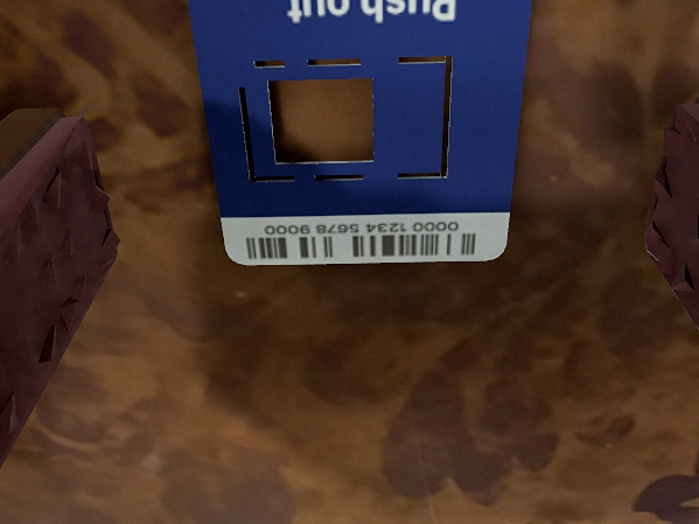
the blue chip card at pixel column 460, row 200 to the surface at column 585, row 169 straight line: 0.8 in
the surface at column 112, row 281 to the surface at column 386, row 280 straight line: 1.8 in
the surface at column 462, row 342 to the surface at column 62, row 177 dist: 3.0 in
